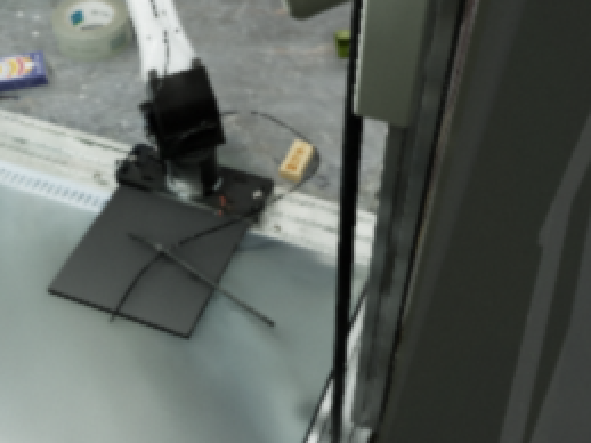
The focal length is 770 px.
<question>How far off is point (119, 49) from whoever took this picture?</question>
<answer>119.9 cm.</answer>
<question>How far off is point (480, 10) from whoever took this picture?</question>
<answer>40.4 cm.</answer>
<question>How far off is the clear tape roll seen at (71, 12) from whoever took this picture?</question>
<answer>121.3 cm.</answer>
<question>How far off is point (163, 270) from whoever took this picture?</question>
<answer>91.8 cm.</answer>
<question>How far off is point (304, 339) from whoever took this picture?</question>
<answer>86.8 cm.</answer>
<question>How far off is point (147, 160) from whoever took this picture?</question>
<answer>102.6 cm.</answer>
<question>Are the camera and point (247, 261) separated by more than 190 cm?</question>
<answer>no</answer>
